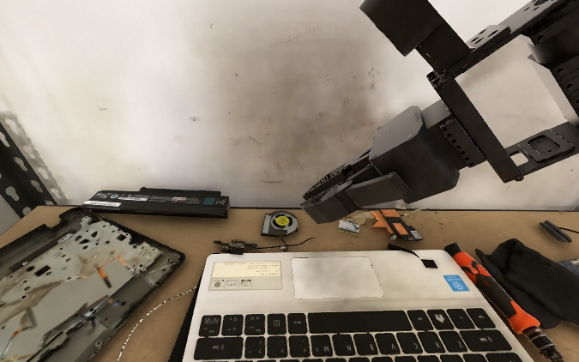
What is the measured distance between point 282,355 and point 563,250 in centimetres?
37.0

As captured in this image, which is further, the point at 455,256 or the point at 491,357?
the point at 455,256

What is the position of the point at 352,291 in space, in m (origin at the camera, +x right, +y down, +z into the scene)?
(0.062, 0.112, 0.245)

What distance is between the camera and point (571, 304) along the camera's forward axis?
9.45 inches

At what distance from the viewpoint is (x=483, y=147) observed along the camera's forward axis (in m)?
0.19

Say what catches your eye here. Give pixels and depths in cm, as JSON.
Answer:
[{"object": "black laptop battery", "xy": [210, 205], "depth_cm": 33.1}, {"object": "grey cooling fan", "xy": [283, 224], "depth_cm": 32.5}, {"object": "orange black screwdriver", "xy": [510, 312], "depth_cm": 23.3}, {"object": "heatsink plate", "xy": [397, 225], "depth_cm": 33.2}]

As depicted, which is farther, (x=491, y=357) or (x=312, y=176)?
(x=312, y=176)

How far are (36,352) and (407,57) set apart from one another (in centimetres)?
45.6

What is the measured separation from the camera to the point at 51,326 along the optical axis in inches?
7.96

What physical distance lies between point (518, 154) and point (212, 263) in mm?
424

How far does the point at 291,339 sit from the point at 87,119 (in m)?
0.37

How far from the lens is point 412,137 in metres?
0.19

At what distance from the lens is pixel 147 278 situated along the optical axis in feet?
0.83

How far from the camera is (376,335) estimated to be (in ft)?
0.69

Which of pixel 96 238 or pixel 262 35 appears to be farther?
pixel 96 238

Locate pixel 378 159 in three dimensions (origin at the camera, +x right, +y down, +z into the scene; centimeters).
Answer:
(7.2, -1.8, 20.5)

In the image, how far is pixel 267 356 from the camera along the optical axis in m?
0.19

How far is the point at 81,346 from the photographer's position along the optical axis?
0.640 ft
